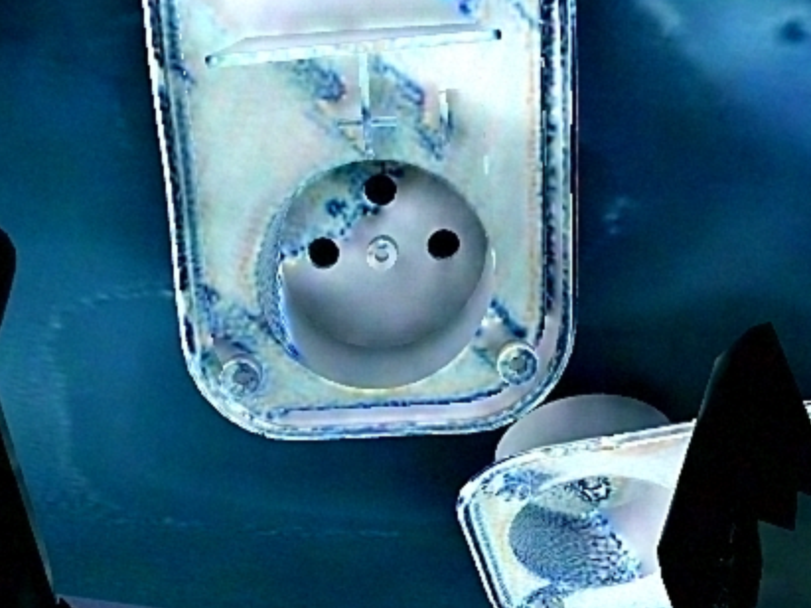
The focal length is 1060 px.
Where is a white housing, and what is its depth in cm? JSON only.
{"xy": [316, 62], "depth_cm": 14.4}
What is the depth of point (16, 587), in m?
0.117
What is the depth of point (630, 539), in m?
0.215
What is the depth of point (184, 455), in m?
0.216
